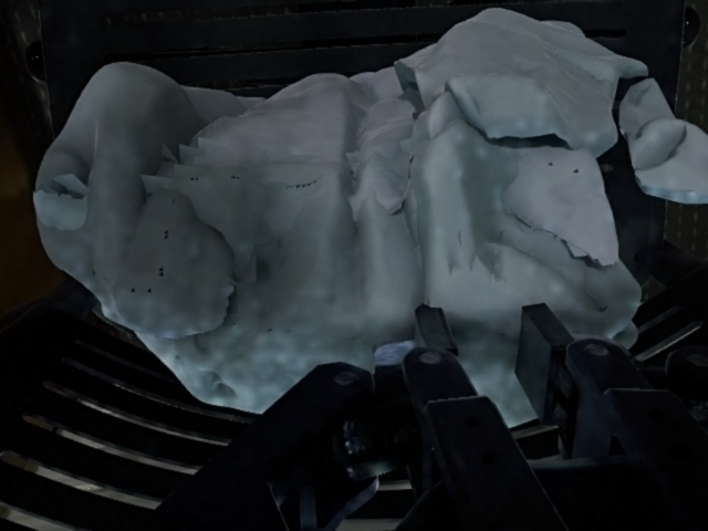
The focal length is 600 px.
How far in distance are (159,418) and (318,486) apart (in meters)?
0.273

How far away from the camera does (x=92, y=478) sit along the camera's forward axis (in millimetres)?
311

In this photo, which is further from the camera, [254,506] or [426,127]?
[426,127]

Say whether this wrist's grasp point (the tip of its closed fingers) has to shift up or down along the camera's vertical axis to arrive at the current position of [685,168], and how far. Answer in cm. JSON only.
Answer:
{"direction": "up", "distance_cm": 4.8}

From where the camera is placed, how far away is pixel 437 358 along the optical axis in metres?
0.123

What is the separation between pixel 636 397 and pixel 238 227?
11.1 cm

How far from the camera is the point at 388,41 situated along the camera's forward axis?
49.8 centimetres

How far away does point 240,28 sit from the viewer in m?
0.445

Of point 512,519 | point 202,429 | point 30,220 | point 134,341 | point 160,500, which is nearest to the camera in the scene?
point 512,519

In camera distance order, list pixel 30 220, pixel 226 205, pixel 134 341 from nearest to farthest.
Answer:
pixel 226 205
pixel 30 220
pixel 134 341

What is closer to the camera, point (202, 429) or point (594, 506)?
point (594, 506)

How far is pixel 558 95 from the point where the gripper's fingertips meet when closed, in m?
0.074

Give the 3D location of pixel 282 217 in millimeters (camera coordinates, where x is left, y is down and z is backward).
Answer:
(21, -14, -175)

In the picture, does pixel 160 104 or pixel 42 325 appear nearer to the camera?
pixel 160 104

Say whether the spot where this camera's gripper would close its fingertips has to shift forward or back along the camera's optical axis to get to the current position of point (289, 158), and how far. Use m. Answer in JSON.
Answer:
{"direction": "forward", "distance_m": 0.027}

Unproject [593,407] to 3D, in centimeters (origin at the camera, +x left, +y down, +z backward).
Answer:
(-4.4, 2.6, -11.0)

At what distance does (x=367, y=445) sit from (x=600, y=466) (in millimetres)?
45

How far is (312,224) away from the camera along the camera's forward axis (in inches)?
6.51

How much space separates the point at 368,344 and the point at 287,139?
3.51 inches

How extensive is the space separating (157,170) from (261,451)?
0.376ft

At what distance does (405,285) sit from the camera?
15.4cm

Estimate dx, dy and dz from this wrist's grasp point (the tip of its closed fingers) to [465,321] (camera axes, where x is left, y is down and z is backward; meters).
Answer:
(0.004, -0.001, 0.016)

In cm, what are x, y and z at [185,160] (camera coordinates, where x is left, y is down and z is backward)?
(5.4, -3.4, -19.2)

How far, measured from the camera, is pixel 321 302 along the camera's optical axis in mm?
155

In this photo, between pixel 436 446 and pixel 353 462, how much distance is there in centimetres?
3.0

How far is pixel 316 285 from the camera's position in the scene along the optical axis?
0.155 m

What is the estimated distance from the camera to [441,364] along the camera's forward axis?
0.121 meters
